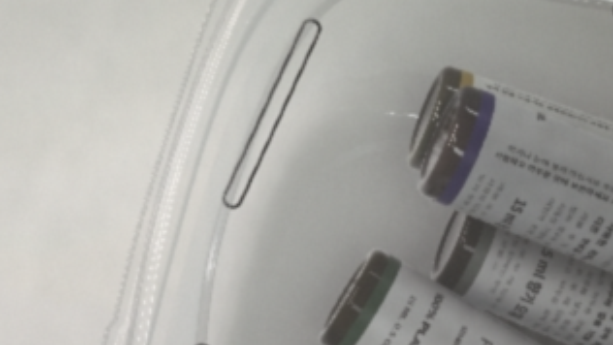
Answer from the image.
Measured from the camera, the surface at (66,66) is 26.5 cm away.
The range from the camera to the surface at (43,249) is 25.5 cm.
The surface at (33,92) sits 26.3 cm from the camera.
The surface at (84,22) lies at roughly 26.8 cm from the camera.
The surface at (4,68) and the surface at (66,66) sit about 1.4 cm from each other.
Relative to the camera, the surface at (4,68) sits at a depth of 26.3 cm.
